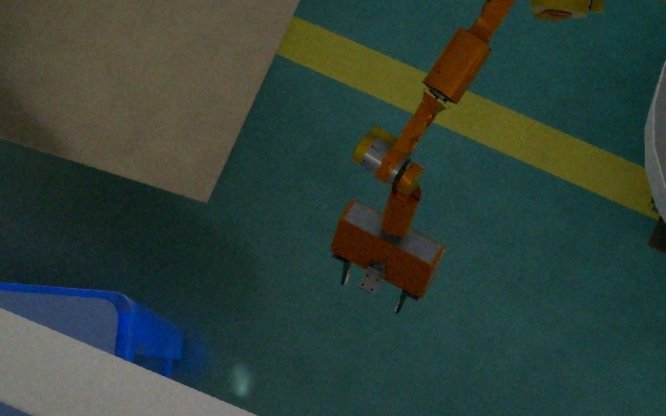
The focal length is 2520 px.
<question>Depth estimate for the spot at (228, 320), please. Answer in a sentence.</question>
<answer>I'd say 437 centimeters.</answer>
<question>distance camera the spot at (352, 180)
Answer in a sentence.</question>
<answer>It's 442 centimeters away.</answer>
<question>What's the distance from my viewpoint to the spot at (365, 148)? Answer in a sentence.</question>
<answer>That's 358 centimeters.</answer>
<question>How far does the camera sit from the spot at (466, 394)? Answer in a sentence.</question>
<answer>The spot at (466, 394) sits about 433 centimeters away.</answer>
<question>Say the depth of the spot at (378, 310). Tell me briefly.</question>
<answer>Roughly 436 centimeters from the viewpoint.</answer>
